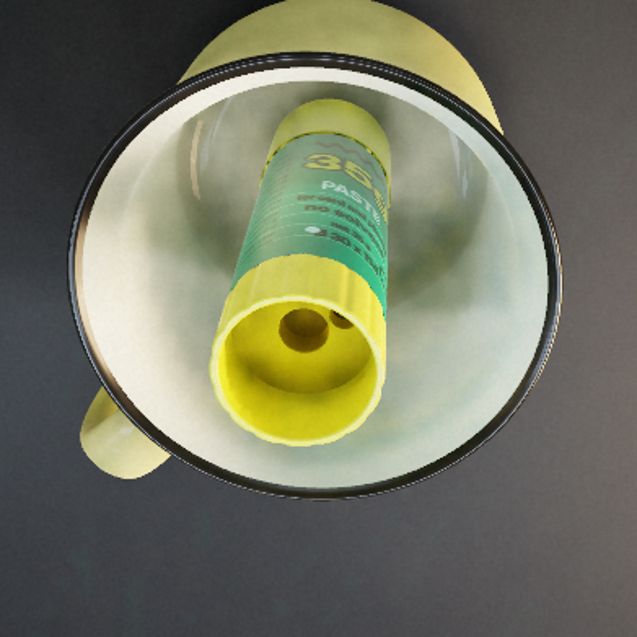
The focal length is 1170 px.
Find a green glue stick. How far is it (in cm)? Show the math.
Pixel: (321, 269)
Edges: (234, 271), (386, 308)
Size in the image = √((386 − 234)² + (308 − 271)²) = 156 px
Real size ≈ 2.8 cm
Distance from the camera = focal length × real size ÷ size in the image = 1170 × 2.8 ÷ 156 = 21.0 cm
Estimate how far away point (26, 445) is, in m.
0.34
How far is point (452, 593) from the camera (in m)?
0.38
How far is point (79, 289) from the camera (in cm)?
22.7
